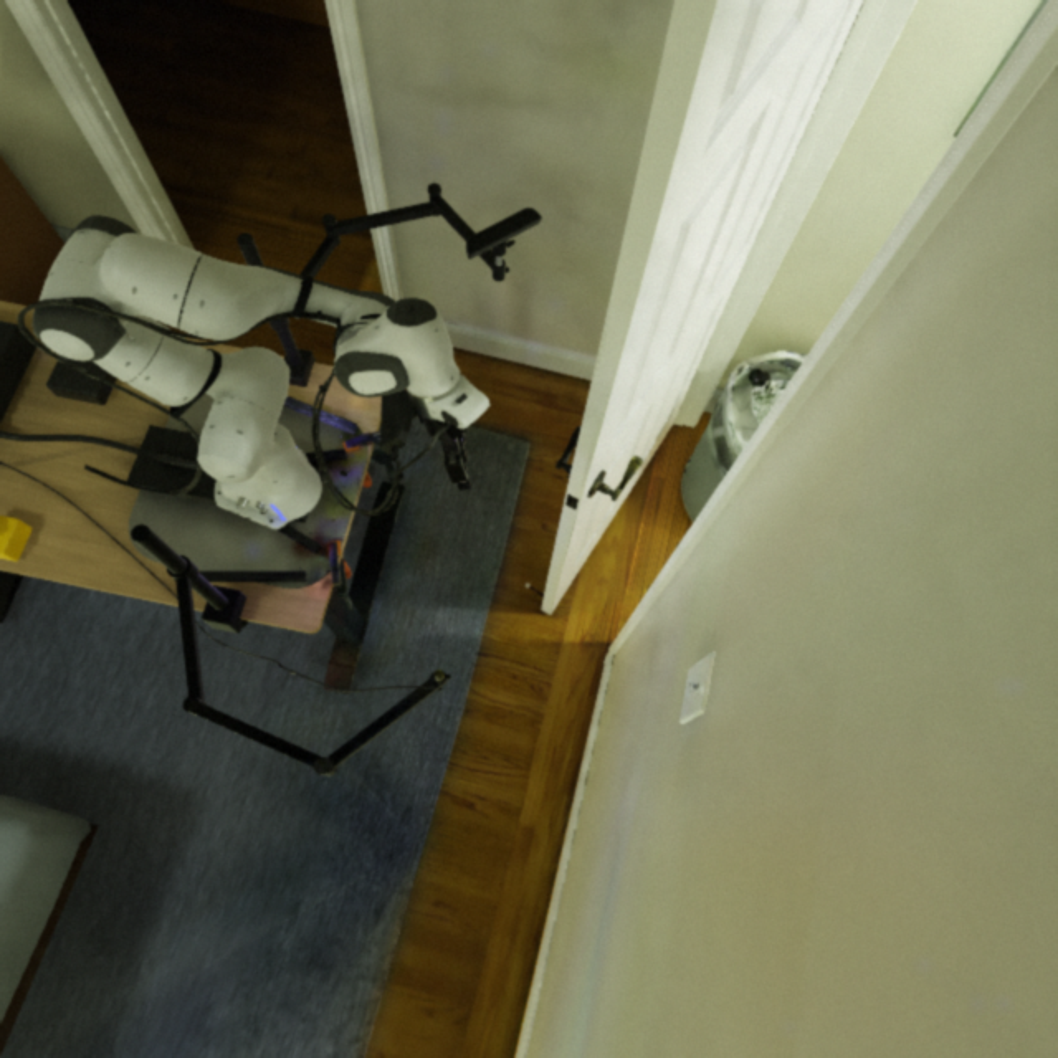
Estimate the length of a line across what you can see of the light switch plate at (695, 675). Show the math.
Actual span ≈ 8.2 cm
Opposite edges: (692, 718), (703, 658)
Span in the image = √((703 - 692)² + (718 - 658)²) = 61 px
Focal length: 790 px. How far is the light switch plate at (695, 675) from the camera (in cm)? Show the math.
Depth = focal length · actual span / span in the image = 790 · 8.2 / 61 = 106.2 cm
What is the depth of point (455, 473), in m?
1.300
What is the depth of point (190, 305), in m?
1.059
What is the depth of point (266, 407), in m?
1.364
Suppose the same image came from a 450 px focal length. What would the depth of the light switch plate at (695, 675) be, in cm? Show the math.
Depth = focal length · actual span / span in the image = 450 · 8.2 / 61 = 60.5 cm
